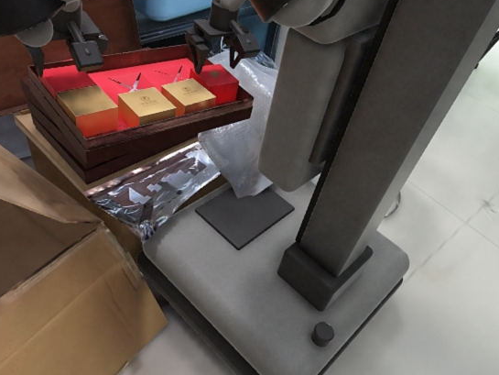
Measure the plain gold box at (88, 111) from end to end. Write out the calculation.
Actual span ≈ 8.7 cm
Edges: (67, 115), (117, 106)
Span in the image = √((117 - 67)² + (115 - 106)²) = 51 px
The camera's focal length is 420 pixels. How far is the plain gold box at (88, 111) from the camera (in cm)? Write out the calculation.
Distance = focal length · actual span / span in the image = 420 · 8.7 / 51 = 71.6 cm
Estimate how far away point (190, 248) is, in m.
0.915
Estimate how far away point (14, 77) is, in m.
1.005
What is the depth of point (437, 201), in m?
1.447
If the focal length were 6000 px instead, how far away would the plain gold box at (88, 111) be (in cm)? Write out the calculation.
Distance = focal length · actual span / span in the image = 6000 · 8.7 / 51 = 1023.5 cm
